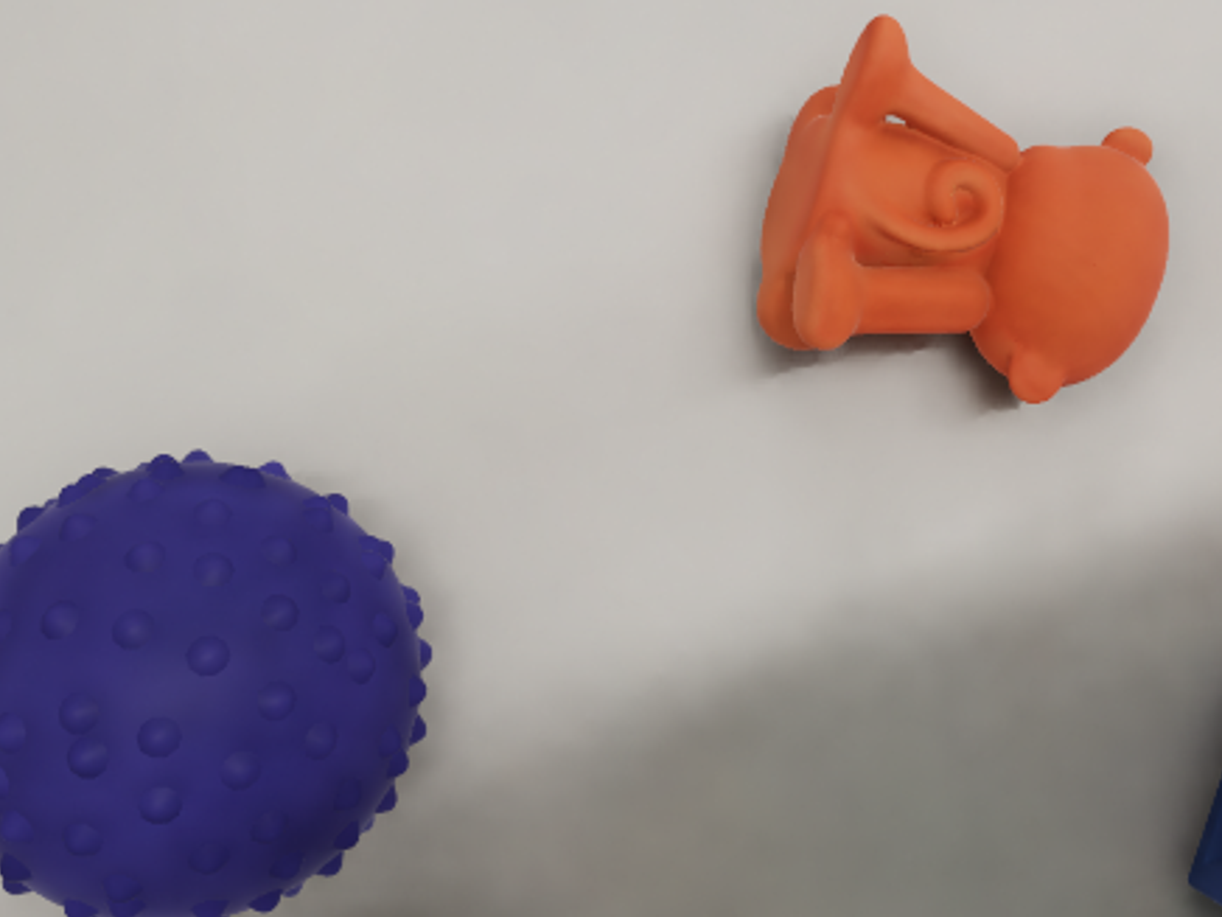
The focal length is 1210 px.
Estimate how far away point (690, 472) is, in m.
0.270
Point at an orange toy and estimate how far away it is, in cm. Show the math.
Position in the image: (945, 178)
Edges: (782, 162), (1159, 288)
Size in the image = √((1159 − 782)² + (288 − 162)²) = 397 px
Actual size ≈ 8.1 cm
Depth = focal length × actual size / size in the image = 1210 × 8.1 / 397 = 24.7 cm
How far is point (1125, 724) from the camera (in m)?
0.264
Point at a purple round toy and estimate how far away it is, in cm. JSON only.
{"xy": [177, 758], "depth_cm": 18.4}
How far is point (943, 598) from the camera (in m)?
0.267
